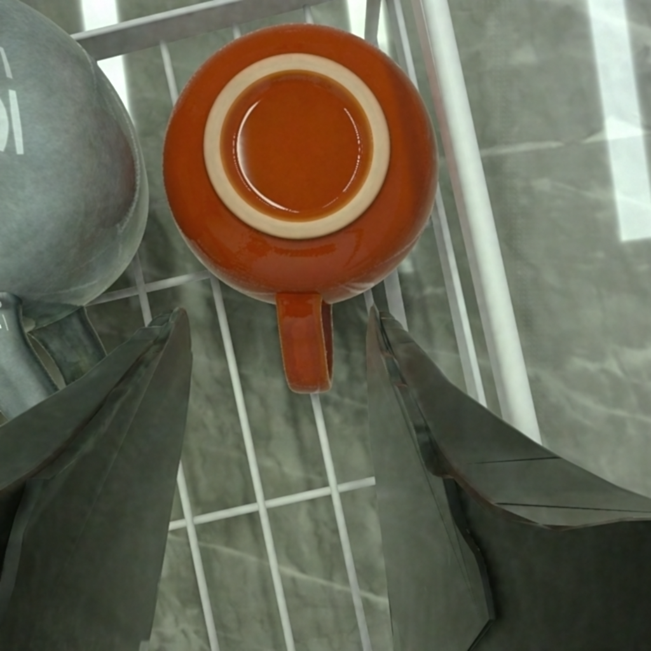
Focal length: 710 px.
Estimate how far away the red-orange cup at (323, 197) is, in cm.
19.9
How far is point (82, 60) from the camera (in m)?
0.189
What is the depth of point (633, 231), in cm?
29.3
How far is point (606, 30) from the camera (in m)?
0.295
